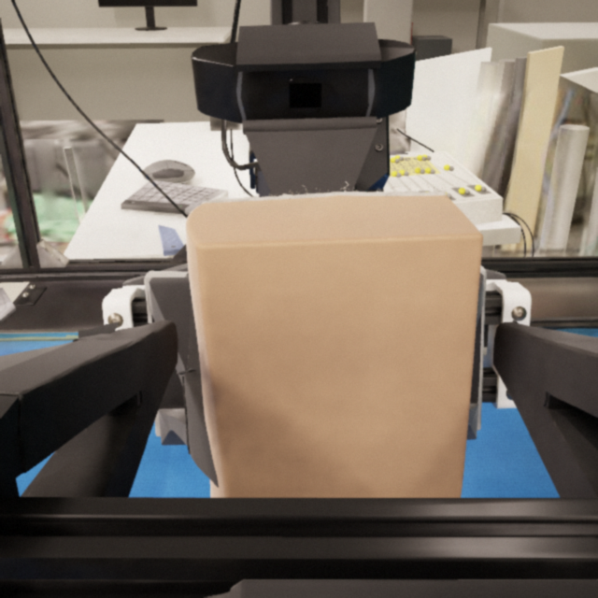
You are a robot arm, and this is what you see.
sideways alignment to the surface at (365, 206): 6mm right.
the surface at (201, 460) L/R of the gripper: Left.
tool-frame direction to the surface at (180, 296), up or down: Down.
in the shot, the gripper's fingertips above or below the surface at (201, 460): Above.
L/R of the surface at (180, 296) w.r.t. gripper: Left.
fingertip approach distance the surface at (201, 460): 7mm.
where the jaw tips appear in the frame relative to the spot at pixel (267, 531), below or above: Above.
